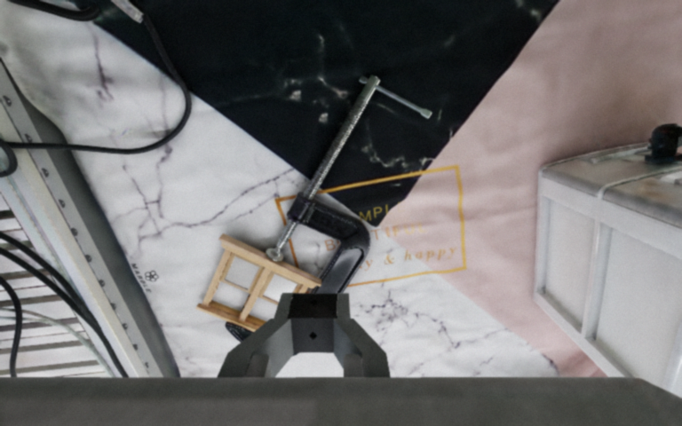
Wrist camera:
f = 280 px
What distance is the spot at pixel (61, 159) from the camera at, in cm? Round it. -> About 36 cm.
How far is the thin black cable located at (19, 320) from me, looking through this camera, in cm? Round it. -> About 36 cm.
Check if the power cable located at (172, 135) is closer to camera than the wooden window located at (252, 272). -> Yes.
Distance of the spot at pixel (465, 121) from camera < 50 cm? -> Yes.
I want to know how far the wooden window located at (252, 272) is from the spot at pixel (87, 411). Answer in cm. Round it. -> About 38 cm.
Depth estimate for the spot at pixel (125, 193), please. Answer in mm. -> About 391 mm.
